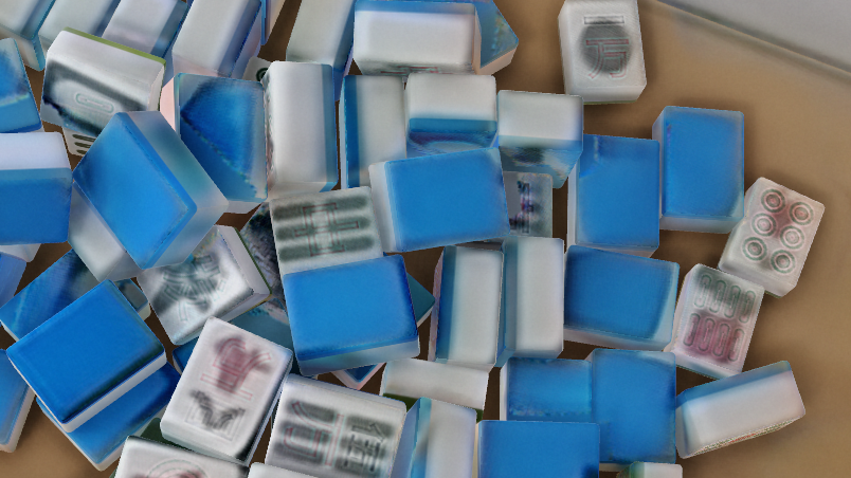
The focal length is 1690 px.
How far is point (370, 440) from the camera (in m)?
0.58
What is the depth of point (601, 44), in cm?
64.1
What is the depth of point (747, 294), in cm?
63.7
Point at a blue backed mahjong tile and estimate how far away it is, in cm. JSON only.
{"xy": [109, 365], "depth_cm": 56.7}
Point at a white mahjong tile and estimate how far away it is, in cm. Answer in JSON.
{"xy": [223, 381], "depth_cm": 57.3}
